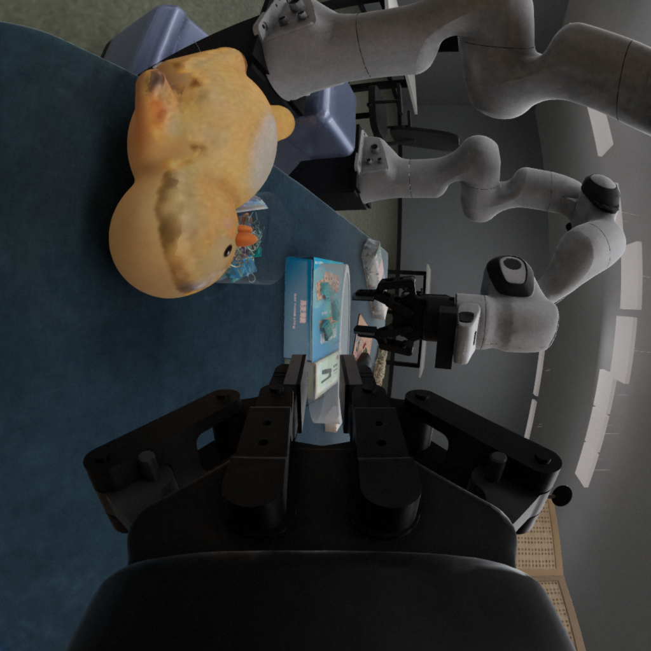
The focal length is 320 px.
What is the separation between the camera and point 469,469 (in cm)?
8.3

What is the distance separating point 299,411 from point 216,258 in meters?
0.123

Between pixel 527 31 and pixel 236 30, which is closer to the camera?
pixel 527 31

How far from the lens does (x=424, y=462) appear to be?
0.330ft

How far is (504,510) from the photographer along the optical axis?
0.061 metres

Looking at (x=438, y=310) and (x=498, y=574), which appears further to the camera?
(x=438, y=310)

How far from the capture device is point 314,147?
0.670 meters

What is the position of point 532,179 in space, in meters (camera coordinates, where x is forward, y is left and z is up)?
(0.640, -0.518, 0.367)

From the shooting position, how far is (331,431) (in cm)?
72.6

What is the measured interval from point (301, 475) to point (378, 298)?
0.463 m

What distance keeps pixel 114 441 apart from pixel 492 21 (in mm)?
509

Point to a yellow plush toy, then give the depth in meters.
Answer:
[206, 174], 0.190 meters

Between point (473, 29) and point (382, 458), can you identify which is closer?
point (382, 458)

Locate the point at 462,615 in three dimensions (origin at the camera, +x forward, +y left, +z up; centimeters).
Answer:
(1.7, -1.1, -2.4)

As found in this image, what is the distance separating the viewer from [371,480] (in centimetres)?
5.8

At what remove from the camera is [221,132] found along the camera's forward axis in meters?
0.180

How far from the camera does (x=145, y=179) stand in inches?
6.95

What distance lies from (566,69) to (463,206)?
0.615 m
